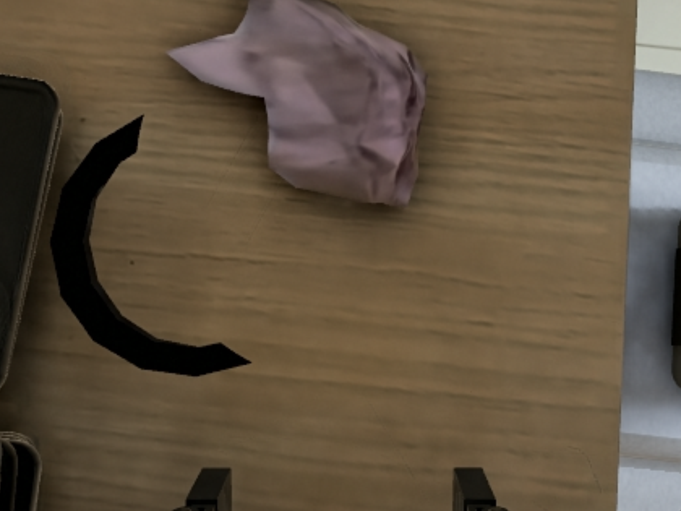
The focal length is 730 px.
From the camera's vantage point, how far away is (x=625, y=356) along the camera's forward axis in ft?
2.21

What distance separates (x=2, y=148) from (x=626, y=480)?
651mm

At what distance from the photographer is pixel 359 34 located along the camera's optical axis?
0.25m

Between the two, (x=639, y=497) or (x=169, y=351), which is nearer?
(x=169, y=351)

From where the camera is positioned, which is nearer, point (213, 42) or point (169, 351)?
point (169, 351)

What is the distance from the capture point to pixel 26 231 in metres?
0.24

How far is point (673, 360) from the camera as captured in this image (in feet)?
2.20

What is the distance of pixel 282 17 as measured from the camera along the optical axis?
0.804 ft

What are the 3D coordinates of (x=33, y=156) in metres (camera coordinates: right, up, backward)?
(-0.099, 0.032, -0.238)

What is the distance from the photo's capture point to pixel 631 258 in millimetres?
683

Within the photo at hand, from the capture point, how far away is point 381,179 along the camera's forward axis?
256 mm

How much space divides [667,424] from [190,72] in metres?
0.58

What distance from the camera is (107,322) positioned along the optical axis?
0.058 feet

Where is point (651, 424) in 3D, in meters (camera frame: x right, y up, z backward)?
(0.283, -0.153, -0.668)

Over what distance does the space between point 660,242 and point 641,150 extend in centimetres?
9.1

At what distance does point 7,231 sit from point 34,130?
3.4cm
